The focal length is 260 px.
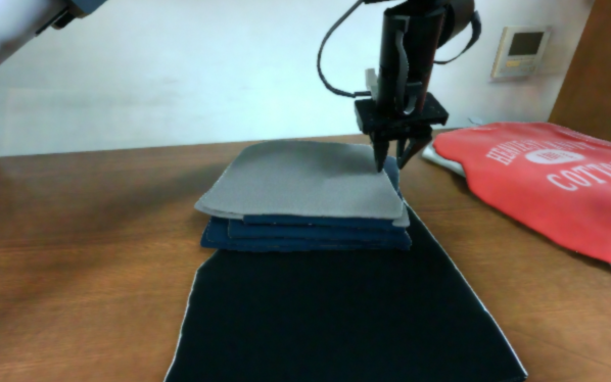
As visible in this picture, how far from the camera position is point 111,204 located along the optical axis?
0.475 m

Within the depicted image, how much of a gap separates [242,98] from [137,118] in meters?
0.286

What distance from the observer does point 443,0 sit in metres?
0.255

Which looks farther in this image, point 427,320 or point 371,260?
point 371,260

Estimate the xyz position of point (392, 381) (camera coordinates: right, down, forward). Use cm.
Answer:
(6.8, 14.8, 20.7)

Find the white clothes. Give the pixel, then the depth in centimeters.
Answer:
(428, 154), 57.5 centimeters

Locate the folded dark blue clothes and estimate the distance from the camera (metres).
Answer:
[306,231], 0.323 metres

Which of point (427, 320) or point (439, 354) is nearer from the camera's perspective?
point (439, 354)

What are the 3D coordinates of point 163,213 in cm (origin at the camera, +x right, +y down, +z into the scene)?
(-23.8, 3.8, 44.3)

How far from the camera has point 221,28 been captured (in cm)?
61.3

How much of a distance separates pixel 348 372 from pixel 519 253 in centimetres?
27.3

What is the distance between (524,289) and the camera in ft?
0.942

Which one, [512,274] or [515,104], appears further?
[515,104]

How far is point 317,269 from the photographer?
31.2cm

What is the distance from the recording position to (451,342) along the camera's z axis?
0.748ft

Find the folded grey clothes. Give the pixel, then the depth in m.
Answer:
[266,185], 0.379 m

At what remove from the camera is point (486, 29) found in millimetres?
661

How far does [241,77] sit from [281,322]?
60.6 centimetres

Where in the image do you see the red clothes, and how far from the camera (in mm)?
(517, 182), 434 mm

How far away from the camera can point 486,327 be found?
0.240 m

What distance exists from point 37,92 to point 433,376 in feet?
3.165
